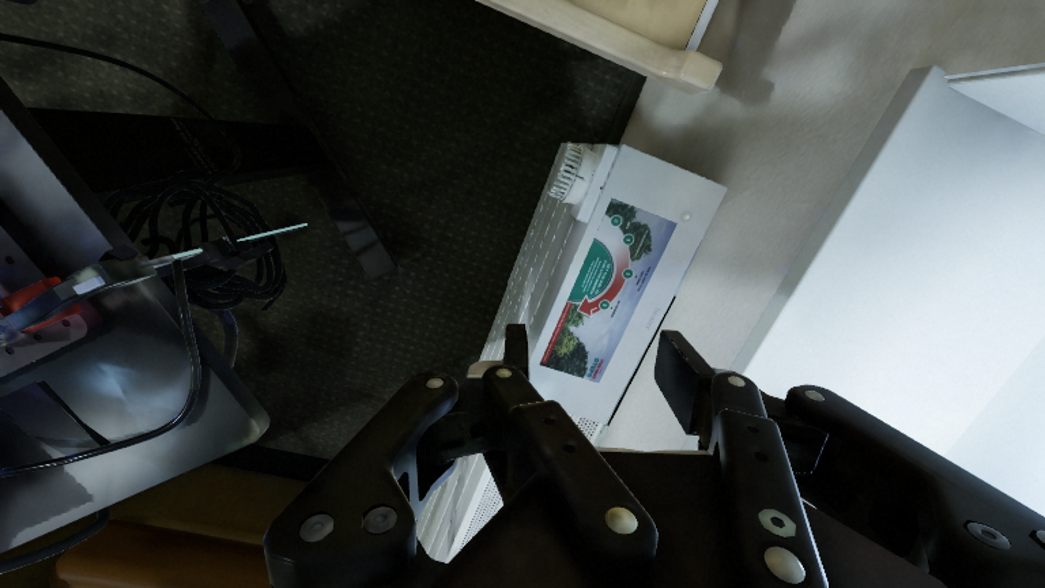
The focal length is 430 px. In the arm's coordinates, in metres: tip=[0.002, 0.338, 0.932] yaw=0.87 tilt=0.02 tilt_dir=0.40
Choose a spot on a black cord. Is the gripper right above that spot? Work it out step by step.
Black cord: at (178, 268)
Spot straight below the gripper: (524, 174)
Gap right in the image: about -0.278 m
Gap up in the image: about -0.030 m
Image right, in the arm's axes = (cos(yaw), sin(yaw)) = (cos(0.87), sin(0.87)) = (0.645, 0.764)
Image up, in the arm's axes = (-sin(yaw), cos(yaw)) = (-0.764, 0.645)
Move = gap right * image right + gap up * image up = -0.278 * (0.645, 0.764) + (-0.030) * (-0.764, 0.645) = (-0.156, -0.232) m
New position = tip + move = (0.002, 0.338) + (-0.156, -0.232) = (-0.154, 0.106) m
Length of the move = sqrt((-0.156)^2 + (-0.232)^2) = 0.280 m
Lined up (within 0.02 m)? 0.280 >= 0.02, so no
